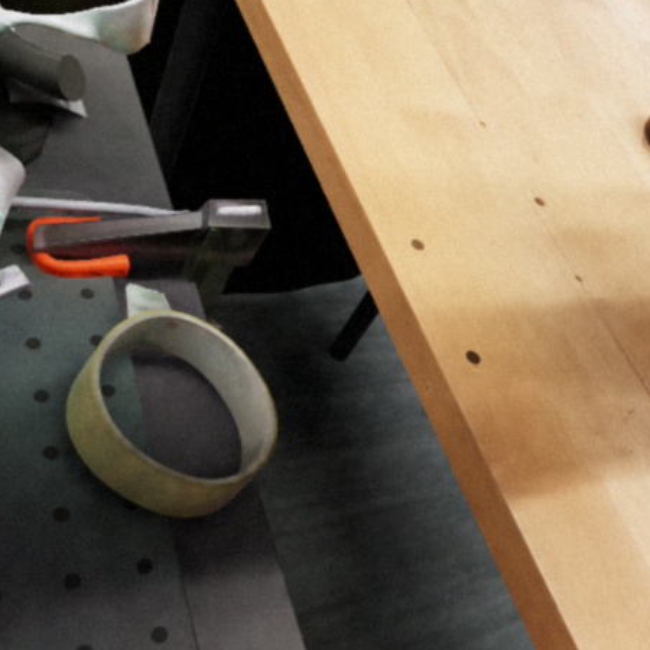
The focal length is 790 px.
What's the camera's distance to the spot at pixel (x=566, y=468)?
Estimated at 40.3 cm.
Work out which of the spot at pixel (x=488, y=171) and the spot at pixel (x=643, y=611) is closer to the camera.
The spot at pixel (x=643, y=611).
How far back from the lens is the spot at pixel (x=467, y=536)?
It's roughly 141.3 cm from the lens.
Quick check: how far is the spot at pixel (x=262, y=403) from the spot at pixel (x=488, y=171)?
28.1 cm or so.
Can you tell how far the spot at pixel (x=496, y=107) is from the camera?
Its depth is about 60.4 cm.
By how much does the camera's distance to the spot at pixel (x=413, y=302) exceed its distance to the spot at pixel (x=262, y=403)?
The gap is 8.6 cm.
